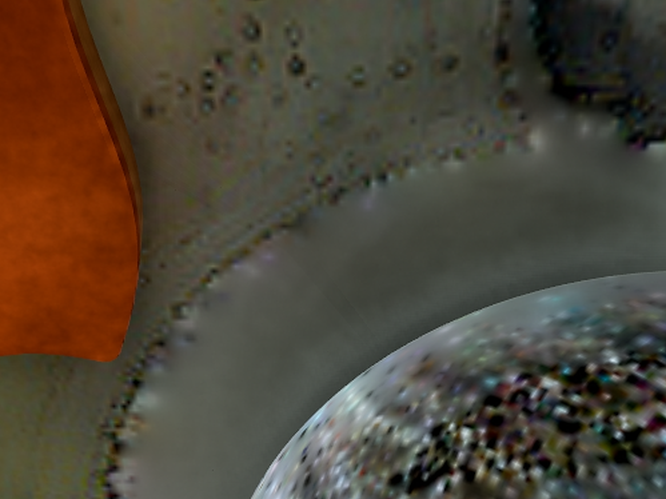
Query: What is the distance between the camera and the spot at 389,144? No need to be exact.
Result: 6 inches.
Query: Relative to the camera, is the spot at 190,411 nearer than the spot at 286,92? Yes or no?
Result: No.
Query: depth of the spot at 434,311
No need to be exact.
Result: 7 inches.
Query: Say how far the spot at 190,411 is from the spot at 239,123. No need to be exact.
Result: 3 inches.
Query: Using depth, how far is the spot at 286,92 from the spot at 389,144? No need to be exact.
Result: 1 inch.
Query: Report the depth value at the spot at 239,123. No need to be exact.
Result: 6 inches.
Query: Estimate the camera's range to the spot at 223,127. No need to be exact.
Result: 6 inches.
